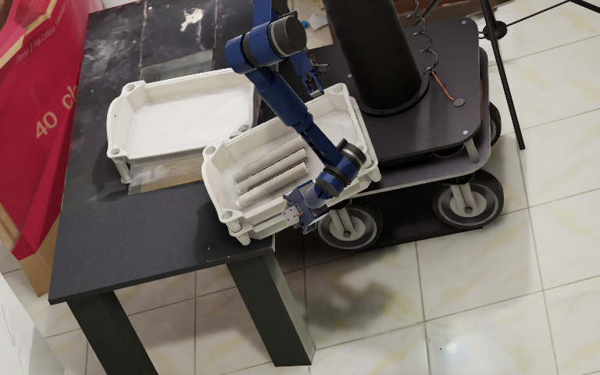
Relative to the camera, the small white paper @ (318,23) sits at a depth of 5.91 metres.
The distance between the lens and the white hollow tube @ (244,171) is 4.71 metres.
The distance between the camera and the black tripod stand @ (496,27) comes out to 5.41 metres.
